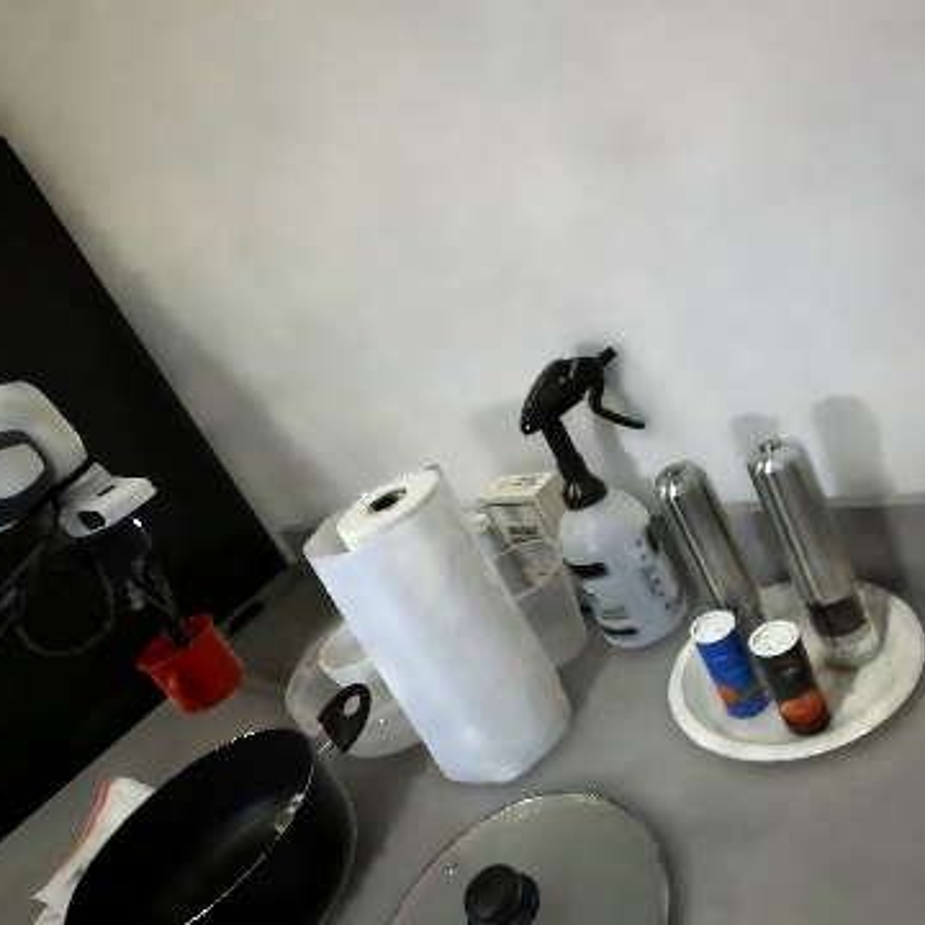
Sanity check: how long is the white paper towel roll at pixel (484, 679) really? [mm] 304 mm.
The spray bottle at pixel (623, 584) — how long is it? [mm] 161 mm.
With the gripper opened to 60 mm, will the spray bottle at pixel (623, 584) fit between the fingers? No.
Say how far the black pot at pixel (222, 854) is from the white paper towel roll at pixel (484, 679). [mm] 377 mm.
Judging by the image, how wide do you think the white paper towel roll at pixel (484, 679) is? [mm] 143 mm.
